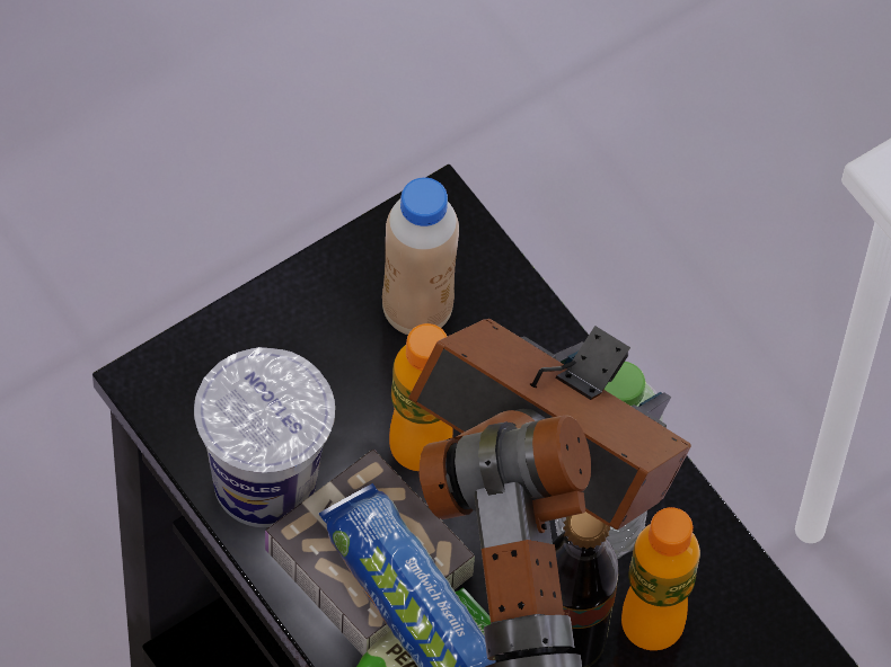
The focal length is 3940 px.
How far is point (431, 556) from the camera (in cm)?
275.8
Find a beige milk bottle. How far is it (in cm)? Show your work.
Location: (426, 264)
Opposite edges: (384, 265), (454, 269)
Span in pixels = √((454 - 384)² + (269 - 265)²) = 70 px
Real span ≈ 5.0 cm
Distance = focal length · real span / span in pixels = 3940 · 5.0 / 70 = 281.4 cm
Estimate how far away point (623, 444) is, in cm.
244.5
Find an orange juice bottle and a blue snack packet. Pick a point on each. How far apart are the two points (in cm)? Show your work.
Orange juice bottle: pixel (646, 596), depth ≈ 268.7 cm
Blue snack packet: pixel (434, 615), depth ≈ 269.4 cm
Gap across the image ≈ 14.5 cm
Depth gap = 269.4 - 268.7 = 0.7 cm
Straight-line distance = √(gap across the image² + depth gap²) = √(14.5² + 0.7²) = 14.5 cm
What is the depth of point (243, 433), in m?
2.709
